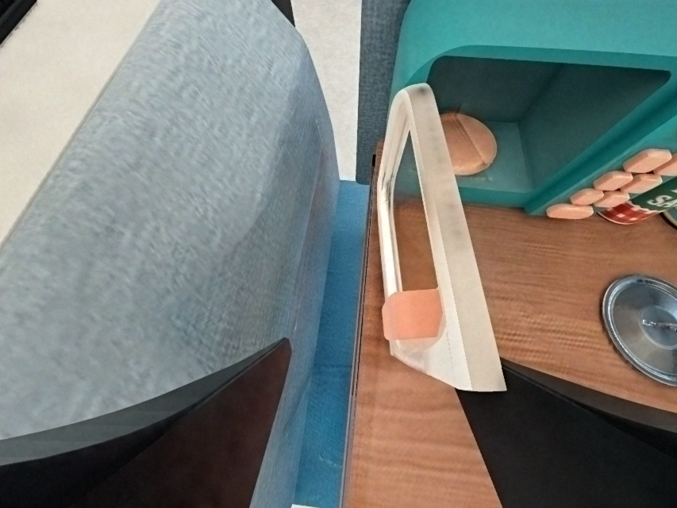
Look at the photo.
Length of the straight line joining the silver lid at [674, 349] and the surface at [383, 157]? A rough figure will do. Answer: 31 centimetres.
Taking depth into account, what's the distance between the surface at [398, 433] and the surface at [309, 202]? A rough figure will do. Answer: 26 centimetres.
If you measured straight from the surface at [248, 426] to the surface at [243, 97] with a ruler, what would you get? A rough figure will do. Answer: 24 centimetres.
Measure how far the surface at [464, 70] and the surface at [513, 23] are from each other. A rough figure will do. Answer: 10 centimetres.
